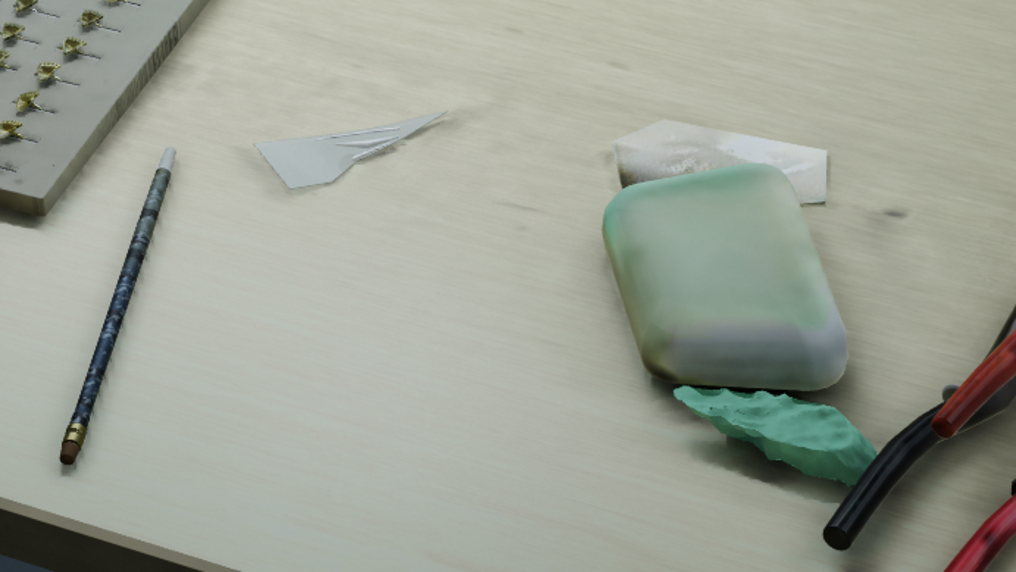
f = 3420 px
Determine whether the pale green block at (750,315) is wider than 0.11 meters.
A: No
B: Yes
A

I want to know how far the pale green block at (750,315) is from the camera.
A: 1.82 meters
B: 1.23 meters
B

